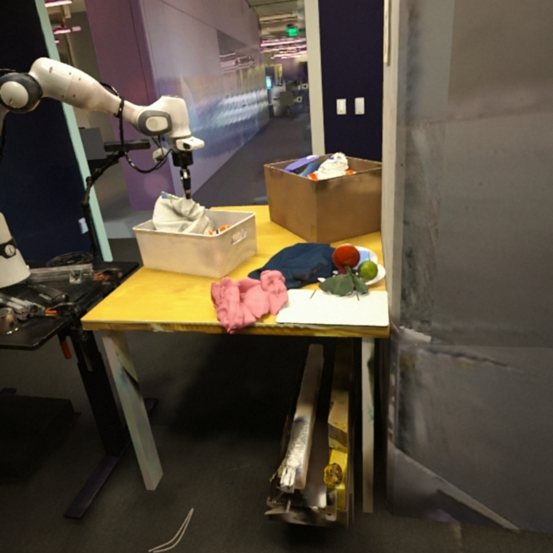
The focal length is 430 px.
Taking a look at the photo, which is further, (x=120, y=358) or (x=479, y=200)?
(x=120, y=358)

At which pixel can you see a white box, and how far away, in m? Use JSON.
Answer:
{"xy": [166, 255], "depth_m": 1.559}

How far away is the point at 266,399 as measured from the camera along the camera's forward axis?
2005 millimetres

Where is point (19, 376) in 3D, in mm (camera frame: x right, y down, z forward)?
(-1410, 547, 2356)

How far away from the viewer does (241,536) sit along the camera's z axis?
55.29 inches

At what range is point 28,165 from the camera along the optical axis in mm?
2924

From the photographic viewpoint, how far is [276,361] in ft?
7.461

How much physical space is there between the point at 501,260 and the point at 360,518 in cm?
97.1

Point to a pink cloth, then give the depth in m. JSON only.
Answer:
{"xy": [243, 303], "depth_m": 1.265}

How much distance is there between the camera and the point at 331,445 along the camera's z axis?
1.307 metres

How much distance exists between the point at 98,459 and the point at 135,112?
4.488ft

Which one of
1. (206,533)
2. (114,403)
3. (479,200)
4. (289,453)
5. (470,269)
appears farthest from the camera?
(114,403)

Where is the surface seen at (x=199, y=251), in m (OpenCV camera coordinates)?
(-0.266, -0.085, 1.479)

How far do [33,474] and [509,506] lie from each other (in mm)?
1733

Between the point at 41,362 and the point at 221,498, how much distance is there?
4.942 ft

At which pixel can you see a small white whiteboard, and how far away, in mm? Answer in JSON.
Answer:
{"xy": [289, 312], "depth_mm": 1223}

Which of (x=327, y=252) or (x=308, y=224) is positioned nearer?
(x=327, y=252)

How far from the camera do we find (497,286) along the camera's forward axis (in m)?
1.033

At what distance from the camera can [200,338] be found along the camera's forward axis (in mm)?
2556

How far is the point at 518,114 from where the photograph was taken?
87.5cm
